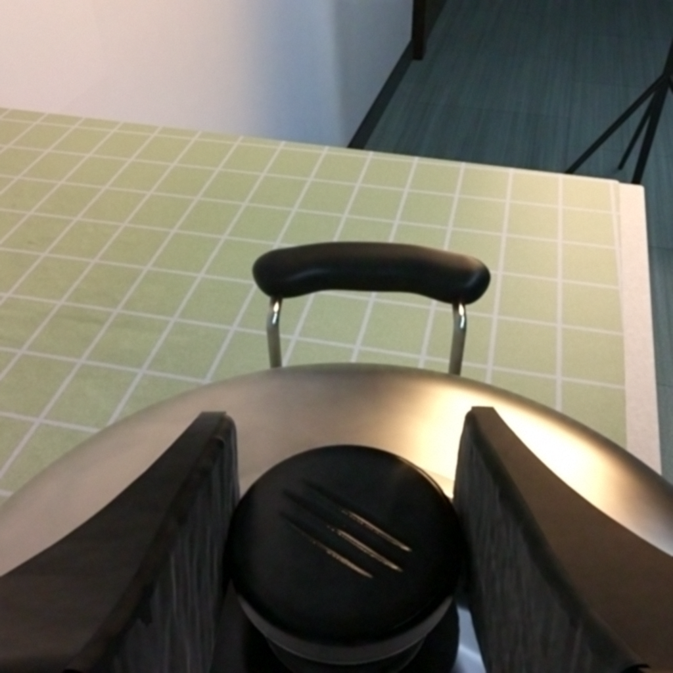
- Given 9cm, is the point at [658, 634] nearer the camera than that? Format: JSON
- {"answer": true}
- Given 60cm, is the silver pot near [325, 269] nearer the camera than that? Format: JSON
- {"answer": true}
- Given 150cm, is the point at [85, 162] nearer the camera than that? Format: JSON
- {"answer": true}
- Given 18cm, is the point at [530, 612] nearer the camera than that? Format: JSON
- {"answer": true}
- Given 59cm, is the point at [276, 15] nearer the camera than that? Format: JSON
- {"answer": false}
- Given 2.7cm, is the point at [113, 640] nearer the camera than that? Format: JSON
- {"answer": false}
